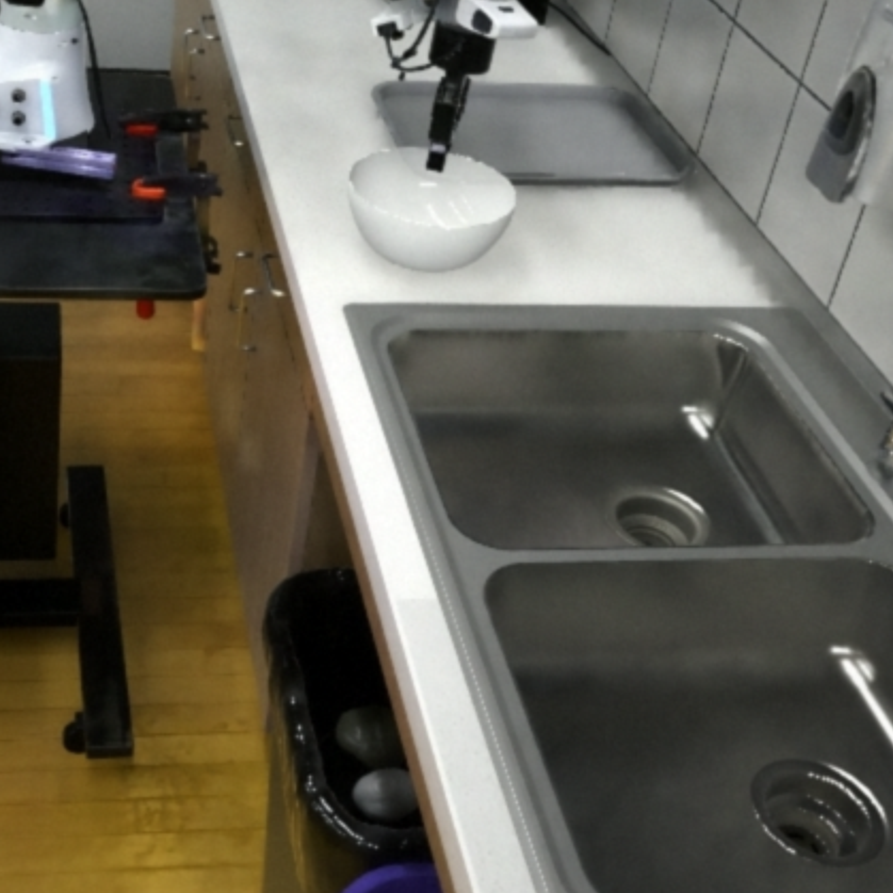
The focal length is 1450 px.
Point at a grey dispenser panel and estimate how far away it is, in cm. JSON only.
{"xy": [840, 173], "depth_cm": 149.1}
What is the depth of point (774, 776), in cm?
127.3
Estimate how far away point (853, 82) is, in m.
1.48
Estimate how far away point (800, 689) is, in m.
1.35
